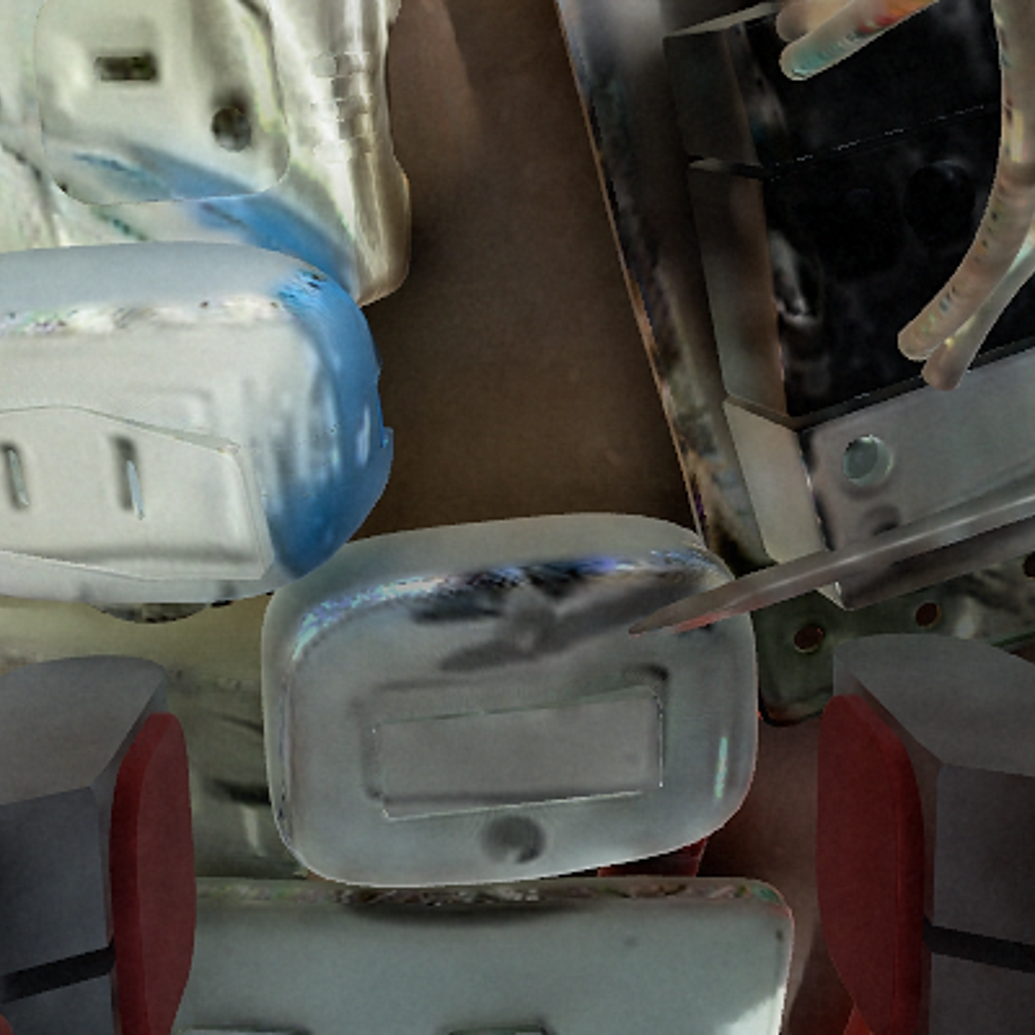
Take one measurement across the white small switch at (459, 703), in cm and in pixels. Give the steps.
Actual size ≈ 5.8 cm
Endpoints: (264, 720), (757, 679)
Size in pixels = √((757 - 264)² + (720 - 679)²) = 495 px
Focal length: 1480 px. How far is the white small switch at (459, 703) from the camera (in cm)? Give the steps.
Distance from the camera = focal length · actual size / size in pixels = 1480 · 5.8 / 495 = 17.3 cm
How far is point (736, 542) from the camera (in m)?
0.185
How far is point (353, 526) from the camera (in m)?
0.171
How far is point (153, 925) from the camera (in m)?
0.145
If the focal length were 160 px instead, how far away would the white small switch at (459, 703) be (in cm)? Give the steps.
Distance from the camera = focal length · actual size / size in pixels = 160 · 5.8 / 495 = 1.9 cm
